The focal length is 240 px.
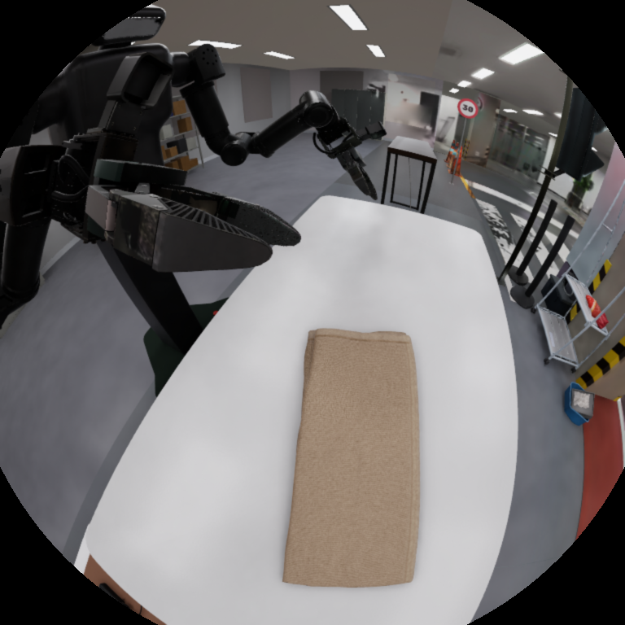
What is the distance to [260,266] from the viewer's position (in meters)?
0.55

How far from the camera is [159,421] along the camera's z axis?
0.30m

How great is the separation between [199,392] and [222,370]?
54 mm

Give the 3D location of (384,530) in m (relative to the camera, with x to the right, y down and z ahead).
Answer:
(0.088, 0.266, 0.198)

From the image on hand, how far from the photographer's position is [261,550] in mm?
192

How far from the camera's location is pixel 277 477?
263mm

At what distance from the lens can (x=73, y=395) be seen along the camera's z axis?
100.5 centimetres

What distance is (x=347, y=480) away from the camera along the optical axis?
0.24 m

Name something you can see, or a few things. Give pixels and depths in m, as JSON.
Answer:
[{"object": "long brown towel", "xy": [343, 534], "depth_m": 0.200}, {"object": "rack", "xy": [547, 360], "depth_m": 1.119}, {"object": "blue bin", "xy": [568, 400], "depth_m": 0.875}]

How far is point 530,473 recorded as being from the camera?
71.2 cm

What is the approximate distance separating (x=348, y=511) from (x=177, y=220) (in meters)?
0.33

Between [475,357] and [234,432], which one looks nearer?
[234,432]

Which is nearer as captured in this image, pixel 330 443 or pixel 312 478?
pixel 312 478

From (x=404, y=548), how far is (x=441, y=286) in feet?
1.66

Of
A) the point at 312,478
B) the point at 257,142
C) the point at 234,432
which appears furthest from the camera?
the point at 257,142

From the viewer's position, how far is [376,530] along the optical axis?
200 millimetres

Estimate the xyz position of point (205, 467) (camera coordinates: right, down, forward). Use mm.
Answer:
(-151, 219, 266)

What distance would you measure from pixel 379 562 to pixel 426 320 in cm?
41.4
